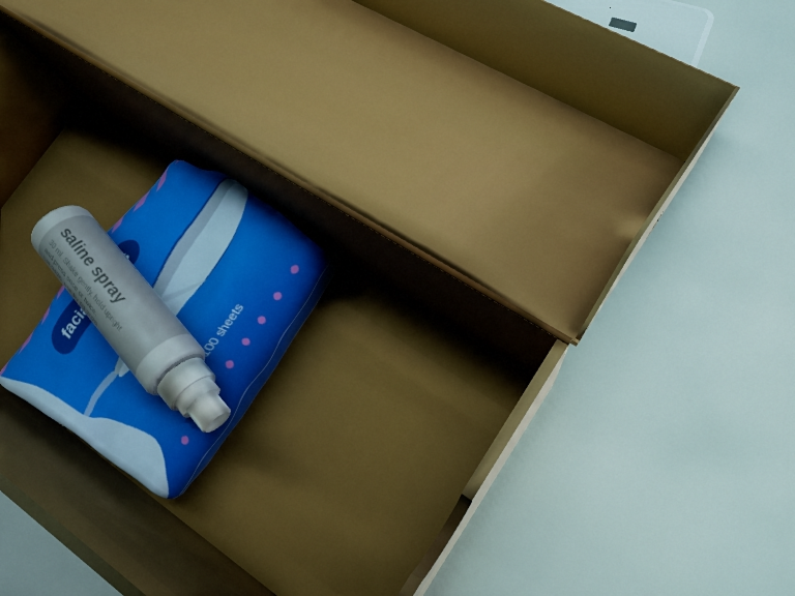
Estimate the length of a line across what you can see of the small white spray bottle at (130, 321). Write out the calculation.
Actual size ≈ 2.7 cm
Edges: (107, 341), (160, 297)
Size in the image = sqrt((160 - 107)^2 + (341 - 297)^2) = 69 px
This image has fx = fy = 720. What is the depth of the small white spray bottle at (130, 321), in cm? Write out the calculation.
Distance = focal length * actual size / size in the image = 720 * 2.7 / 69 = 28.2 cm
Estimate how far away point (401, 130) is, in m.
0.297
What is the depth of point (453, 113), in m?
0.317
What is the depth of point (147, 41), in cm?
30.5
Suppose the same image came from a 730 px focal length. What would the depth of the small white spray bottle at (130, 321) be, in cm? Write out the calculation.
Distance = focal length * actual size / size in the image = 730 * 2.7 / 69 = 28.6 cm
